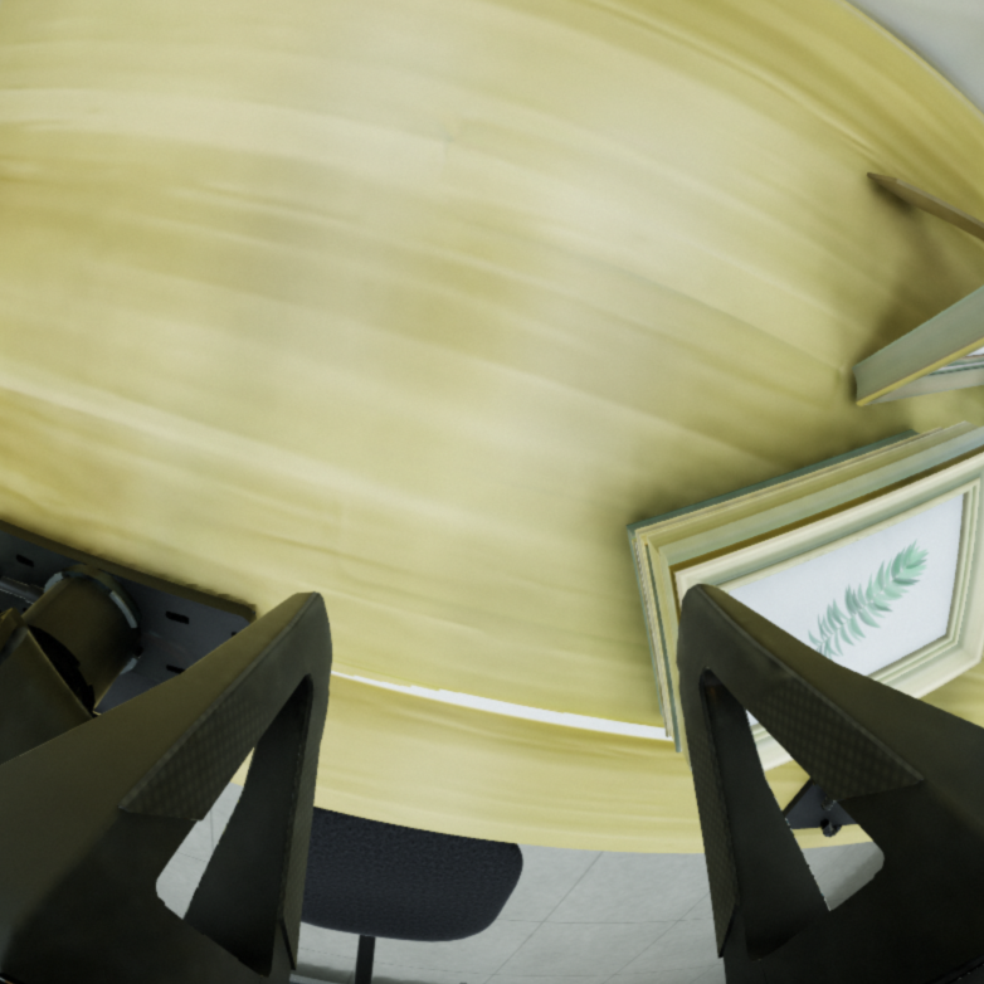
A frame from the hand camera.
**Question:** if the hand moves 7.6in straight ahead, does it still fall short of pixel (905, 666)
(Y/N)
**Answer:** N

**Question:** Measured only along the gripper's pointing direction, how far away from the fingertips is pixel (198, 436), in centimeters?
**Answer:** About 16.6cm

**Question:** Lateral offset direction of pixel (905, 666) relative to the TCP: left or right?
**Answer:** Right

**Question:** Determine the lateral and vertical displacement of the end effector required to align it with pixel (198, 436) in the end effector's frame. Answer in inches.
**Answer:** Left 5.6in / down 1.6in

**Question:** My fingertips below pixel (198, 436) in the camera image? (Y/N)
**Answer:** Y

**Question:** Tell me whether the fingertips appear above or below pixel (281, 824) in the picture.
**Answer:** Above

